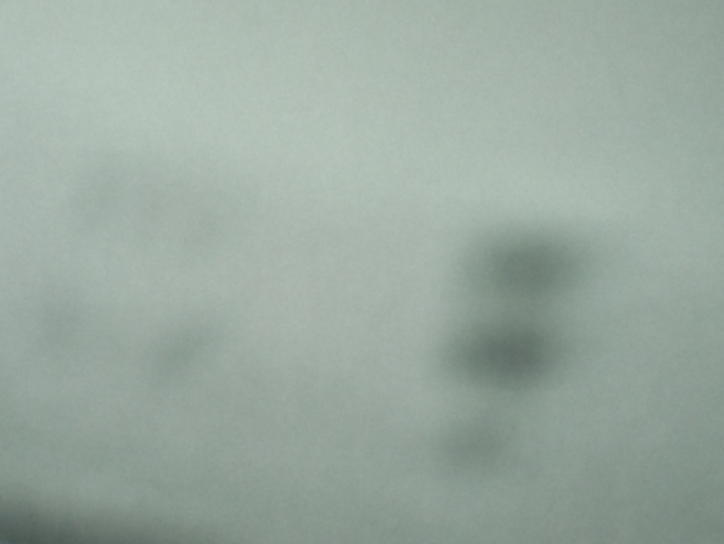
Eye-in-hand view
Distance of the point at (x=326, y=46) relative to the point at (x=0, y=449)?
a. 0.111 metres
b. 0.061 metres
b

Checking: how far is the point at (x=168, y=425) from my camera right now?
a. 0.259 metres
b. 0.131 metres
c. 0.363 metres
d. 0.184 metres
b

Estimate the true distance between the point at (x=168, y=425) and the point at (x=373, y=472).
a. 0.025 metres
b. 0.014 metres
a

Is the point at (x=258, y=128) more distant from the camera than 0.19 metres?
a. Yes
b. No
b

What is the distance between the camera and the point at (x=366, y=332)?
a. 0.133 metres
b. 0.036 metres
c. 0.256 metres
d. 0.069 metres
a

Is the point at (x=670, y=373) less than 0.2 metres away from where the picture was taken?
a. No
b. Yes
b

